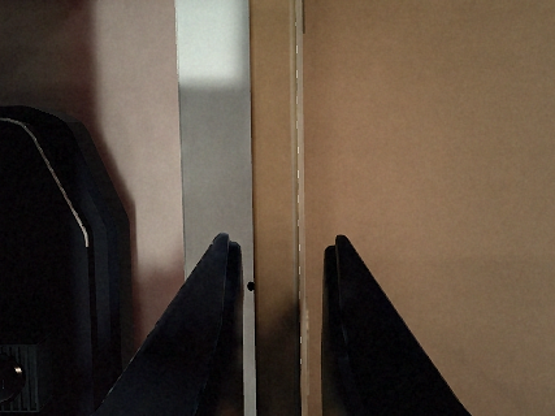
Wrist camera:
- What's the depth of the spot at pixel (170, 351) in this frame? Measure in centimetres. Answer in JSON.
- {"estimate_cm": 8.0}
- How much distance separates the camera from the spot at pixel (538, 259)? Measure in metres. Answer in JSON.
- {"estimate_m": 0.155}
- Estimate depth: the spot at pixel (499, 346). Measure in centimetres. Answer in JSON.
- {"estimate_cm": 15.7}
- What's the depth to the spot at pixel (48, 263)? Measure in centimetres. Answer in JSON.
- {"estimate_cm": 80.7}
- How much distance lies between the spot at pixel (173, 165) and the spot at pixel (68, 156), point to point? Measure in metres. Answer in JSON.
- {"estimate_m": 0.144}
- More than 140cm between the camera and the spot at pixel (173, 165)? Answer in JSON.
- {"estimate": false}
